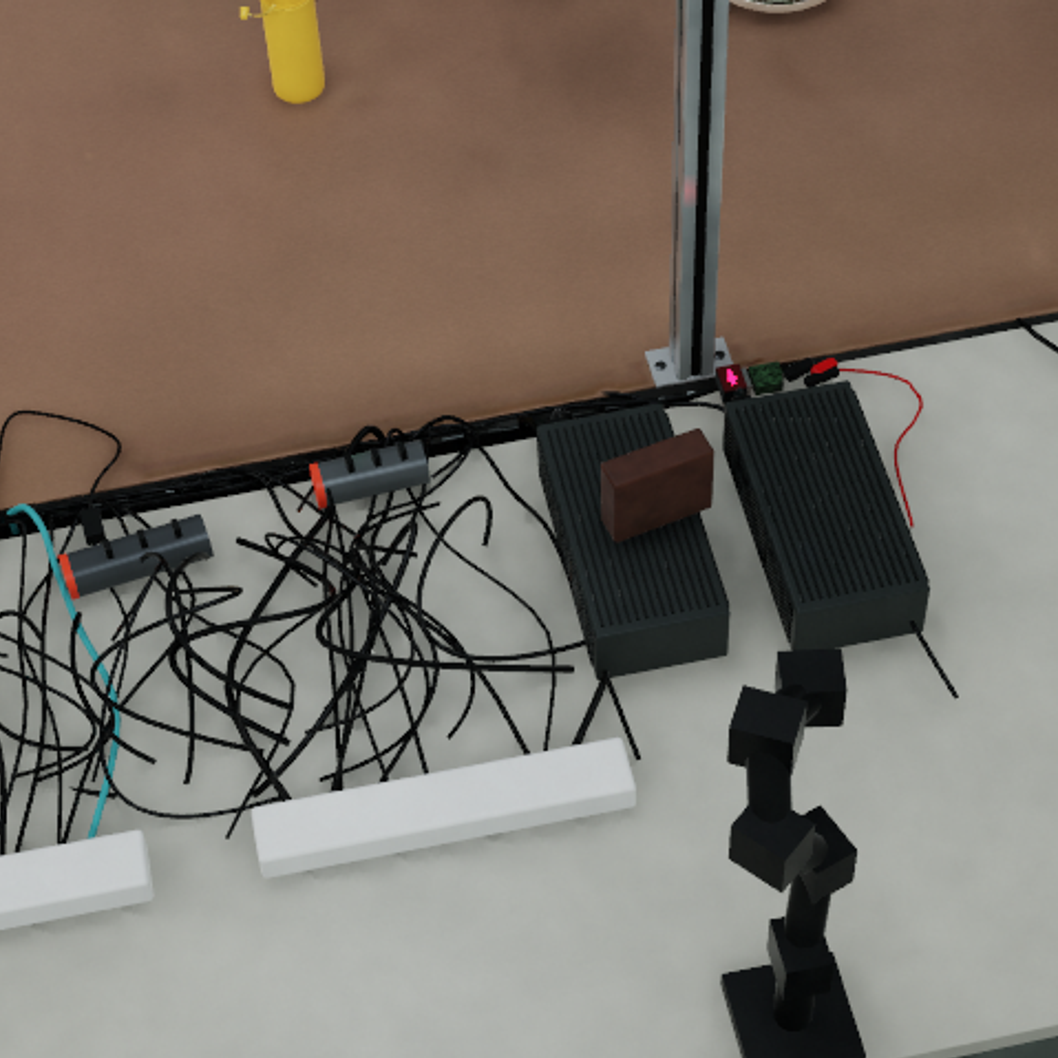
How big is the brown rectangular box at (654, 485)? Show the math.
Real size: about 11.4 cm
Edges: (600, 505), (713, 464)
Apparent size = sqrt((713 - 600)^2 + (505 - 464)^2) = 120 px
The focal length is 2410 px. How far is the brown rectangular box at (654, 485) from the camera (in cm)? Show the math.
Depth = focal length * real size / apparent size = 2410 * 11.4 / 120 = 228.9 cm
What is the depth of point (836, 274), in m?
2.609
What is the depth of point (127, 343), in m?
2.609
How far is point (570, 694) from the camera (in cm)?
230.5
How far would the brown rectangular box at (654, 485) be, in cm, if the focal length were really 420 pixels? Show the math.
Depth = focal length * real size / apparent size = 420 * 11.4 / 120 = 39.9 cm
